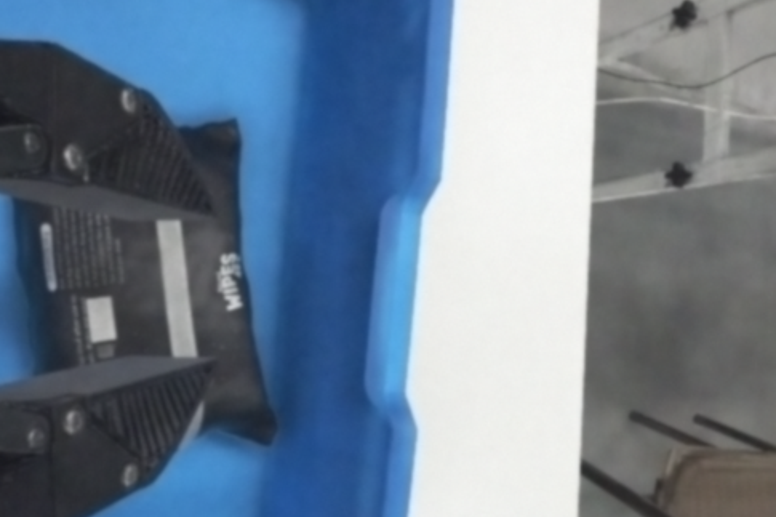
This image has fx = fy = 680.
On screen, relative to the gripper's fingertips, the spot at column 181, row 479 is lower.
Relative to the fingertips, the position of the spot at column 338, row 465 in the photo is lower.
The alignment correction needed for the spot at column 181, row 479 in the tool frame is 4 centimetres to the left and 8 centimetres down.
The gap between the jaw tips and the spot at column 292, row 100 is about 13 centimetres.
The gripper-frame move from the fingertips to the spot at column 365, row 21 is 4 centimetres to the right, 11 centimetres up and 8 centimetres forward.
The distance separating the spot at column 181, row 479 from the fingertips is 11 centimetres.
